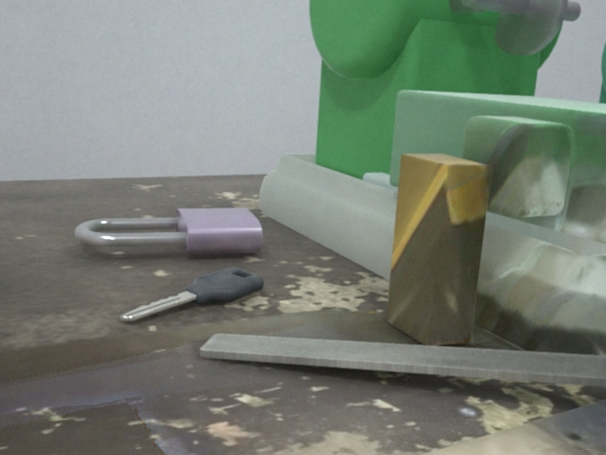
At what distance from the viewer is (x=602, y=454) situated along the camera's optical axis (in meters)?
0.205

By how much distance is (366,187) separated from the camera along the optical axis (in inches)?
16.58

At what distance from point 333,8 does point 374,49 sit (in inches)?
2.00

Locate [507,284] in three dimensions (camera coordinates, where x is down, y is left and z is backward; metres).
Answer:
(0.025, -0.092, -0.304)

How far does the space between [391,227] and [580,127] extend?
0.128 m

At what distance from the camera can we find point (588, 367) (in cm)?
24.7

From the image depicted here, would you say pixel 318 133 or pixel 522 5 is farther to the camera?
pixel 318 133

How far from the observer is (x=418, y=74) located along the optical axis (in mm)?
406

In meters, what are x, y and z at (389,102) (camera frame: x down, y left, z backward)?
(-0.077, -0.054, -0.422)

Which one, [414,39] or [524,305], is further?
[414,39]

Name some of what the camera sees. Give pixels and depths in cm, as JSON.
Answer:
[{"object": "padlock", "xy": [210, 223], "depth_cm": 40.7}, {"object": "key", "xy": [235, 282], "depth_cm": 34.4}, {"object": "small block", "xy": [442, 281], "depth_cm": 29.1}]

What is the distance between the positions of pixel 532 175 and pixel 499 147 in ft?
0.059

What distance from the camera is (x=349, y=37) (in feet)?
1.381

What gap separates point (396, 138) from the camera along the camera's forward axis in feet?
1.241

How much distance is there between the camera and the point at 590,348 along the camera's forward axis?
276 millimetres

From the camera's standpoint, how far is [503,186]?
28.2 centimetres

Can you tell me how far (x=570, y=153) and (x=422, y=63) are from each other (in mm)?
142

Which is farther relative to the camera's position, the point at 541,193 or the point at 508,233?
the point at 508,233
